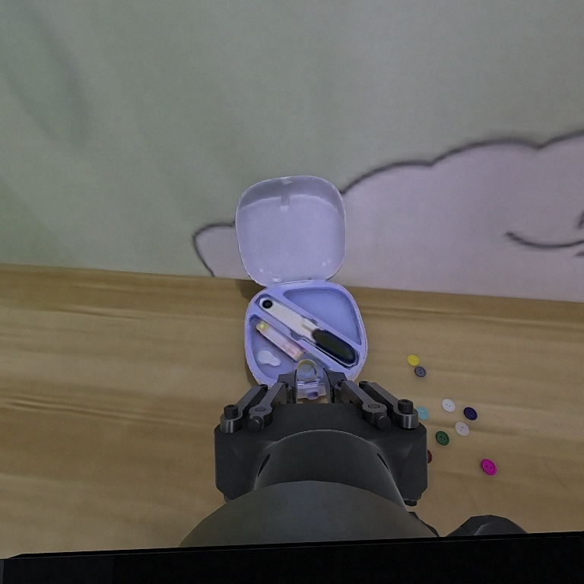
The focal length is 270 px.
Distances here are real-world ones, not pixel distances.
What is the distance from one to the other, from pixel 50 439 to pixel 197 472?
0.150m

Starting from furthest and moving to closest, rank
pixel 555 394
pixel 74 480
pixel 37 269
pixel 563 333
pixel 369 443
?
1. pixel 37 269
2. pixel 563 333
3. pixel 555 394
4. pixel 74 480
5. pixel 369 443

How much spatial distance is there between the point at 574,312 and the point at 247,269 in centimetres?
37.8

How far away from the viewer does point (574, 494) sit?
0.699 ft

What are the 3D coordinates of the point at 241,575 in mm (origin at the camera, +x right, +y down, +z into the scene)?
(-2, 14, 13)

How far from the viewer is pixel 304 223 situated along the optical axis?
291mm

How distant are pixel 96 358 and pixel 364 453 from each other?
0.329 metres

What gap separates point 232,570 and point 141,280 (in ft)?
1.351

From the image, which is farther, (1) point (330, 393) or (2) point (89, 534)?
(2) point (89, 534)

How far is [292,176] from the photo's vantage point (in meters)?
0.260

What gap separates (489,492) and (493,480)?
10 millimetres

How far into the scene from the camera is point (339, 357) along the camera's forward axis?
0.244 m

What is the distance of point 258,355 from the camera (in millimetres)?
258

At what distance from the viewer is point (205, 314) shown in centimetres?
33.0

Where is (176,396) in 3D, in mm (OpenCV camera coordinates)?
(-118, 107, 273)

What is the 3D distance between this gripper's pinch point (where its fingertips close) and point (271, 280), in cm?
11.9

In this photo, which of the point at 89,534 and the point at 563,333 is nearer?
the point at 89,534

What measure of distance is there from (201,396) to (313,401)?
114mm

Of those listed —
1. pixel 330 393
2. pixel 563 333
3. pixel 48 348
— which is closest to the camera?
pixel 330 393

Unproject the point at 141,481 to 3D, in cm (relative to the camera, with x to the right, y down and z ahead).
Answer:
(-13.1, 16.5, 23.2)

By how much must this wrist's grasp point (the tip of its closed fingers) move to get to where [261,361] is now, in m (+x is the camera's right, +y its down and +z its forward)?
(-0.045, -0.004, 0.021)

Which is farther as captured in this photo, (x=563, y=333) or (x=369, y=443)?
(x=563, y=333)

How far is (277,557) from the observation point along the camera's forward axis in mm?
13

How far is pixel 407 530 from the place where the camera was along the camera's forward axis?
0.043 m

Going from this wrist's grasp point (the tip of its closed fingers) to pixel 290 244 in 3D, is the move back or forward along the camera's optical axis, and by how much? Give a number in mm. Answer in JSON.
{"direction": "forward", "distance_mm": 65}

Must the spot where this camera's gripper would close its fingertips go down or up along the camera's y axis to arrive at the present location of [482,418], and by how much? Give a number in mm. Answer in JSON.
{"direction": "down", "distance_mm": 47}

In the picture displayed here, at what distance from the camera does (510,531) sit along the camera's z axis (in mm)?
72
